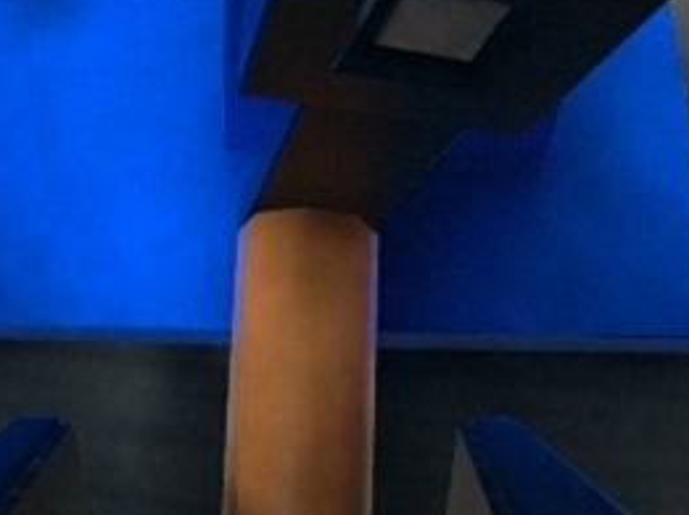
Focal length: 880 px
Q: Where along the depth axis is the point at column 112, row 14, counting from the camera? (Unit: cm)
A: 12.4 centimeters.
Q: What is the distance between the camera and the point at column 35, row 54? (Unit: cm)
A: 12.2 centimeters.
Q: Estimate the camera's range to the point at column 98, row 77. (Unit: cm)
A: 12.0 centimeters.
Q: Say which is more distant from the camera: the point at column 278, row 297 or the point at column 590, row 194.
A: The point at column 590, row 194.
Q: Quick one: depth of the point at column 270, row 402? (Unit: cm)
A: 8.3 centimeters.
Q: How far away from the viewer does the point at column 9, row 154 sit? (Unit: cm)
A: 11.6 centimeters.
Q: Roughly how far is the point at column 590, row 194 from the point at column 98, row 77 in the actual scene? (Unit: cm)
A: 7.0 centimeters.
